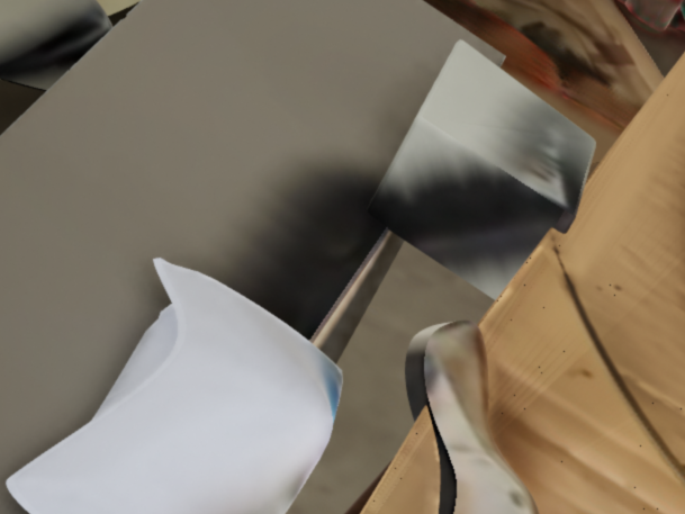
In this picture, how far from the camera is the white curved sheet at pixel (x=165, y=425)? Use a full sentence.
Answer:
Looking through the camera, the white curved sheet at pixel (x=165, y=425) is about 55.9 centimetres away.
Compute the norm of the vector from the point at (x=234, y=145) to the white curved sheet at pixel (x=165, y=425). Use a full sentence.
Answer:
The distance separating the point at (x=234, y=145) and the white curved sheet at pixel (x=165, y=425) is roughly 15.4 centimetres.
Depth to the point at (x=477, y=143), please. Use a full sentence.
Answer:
Measured from the camera, the point at (x=477, y=143) is 67.9 centimetres away.
